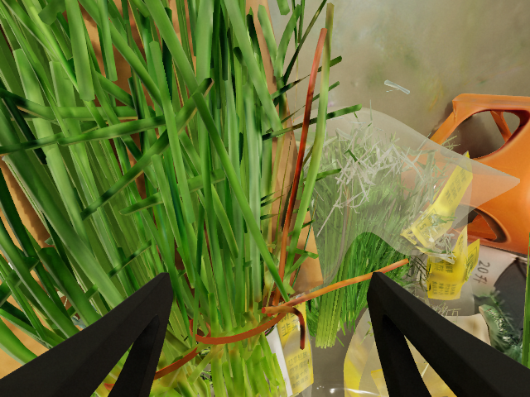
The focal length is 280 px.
Relative to the gripper, the surface at (183, 110) is on the left.
Looking through the camera, the surface at (153, 42) is about 133mm away.
Lining my fingers up with the surface at (188, 334) takes a sideways move of 66mm to the left.
The surface at (153, 42) lies to the gripper's left.
For the fingertips to be even with the surface at (188, 334), the arm must advance 67mm.
